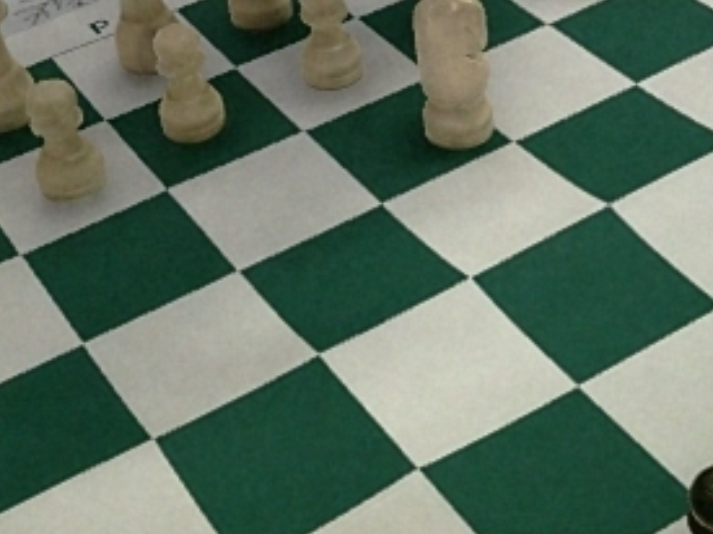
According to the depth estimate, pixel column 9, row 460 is 0.303 m from the camera.
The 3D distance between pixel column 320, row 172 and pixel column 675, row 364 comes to 0.103 m.
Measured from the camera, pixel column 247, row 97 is 0.392 m away.
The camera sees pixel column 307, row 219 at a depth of 0.351 m.
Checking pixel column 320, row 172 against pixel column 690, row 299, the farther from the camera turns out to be pixel column 320, row 172.
